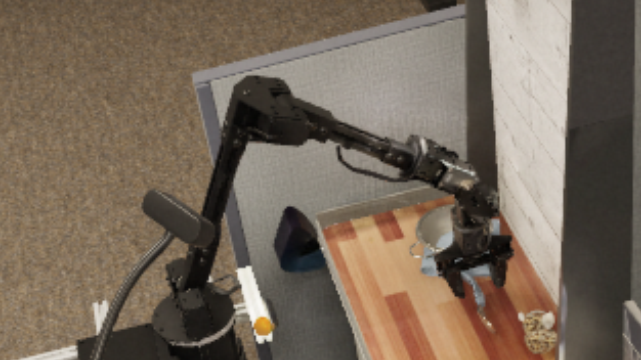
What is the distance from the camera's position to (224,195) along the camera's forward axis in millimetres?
1477

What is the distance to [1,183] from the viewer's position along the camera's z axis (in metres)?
2.98

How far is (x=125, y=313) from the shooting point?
8.386 ft

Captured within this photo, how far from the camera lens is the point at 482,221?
5.203 ft

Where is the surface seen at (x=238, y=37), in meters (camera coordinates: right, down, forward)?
(-0.207, -0.358, 3.367)

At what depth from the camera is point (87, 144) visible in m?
3.06

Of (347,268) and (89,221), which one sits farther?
(89,221)

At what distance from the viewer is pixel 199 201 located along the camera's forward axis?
2.82 m

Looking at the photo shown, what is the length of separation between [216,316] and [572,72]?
20.44 inches

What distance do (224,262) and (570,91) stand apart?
1415 millimetres

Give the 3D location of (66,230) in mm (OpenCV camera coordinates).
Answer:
(-539, 106, 2804)

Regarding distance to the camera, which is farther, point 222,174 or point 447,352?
point 447,352

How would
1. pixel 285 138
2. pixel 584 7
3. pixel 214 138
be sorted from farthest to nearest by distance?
pixel 214 138 > pixel 285 138 > pixel 584 7

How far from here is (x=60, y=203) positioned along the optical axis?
288.7 cm

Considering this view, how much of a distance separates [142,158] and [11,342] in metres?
0.61

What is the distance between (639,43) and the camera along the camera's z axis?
6.068 ft

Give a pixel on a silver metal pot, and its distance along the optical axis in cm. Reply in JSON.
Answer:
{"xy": [437, 221], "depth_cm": 177.5}

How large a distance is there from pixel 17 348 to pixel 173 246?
38.7cm
